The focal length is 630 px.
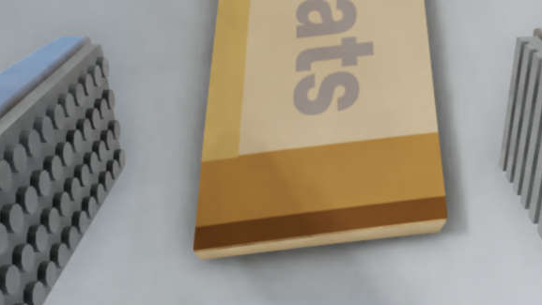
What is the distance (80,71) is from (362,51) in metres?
0.062

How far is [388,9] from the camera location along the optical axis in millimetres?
135

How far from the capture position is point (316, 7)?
138 mm

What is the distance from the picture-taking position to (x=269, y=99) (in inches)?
5.14

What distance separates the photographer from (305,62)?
0.133m

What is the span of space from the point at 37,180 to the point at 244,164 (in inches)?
2.18

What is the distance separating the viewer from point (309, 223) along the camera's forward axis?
11.9cm

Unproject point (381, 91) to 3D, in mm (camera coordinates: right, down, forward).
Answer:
(23, -12, 128)

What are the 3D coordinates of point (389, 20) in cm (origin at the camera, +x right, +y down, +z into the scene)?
(2.5, -2.8, 13.4)

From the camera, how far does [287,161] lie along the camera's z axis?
0.124 metres

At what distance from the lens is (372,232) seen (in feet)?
0.394

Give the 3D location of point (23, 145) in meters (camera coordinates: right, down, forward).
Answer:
(-0.027, -0.001, 0.072)

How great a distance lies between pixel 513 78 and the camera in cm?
9.6

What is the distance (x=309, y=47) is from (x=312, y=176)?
0.029 meters

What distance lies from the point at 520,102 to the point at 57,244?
68 mm

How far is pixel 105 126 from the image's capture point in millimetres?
101

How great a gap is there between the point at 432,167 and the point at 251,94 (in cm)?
4.0
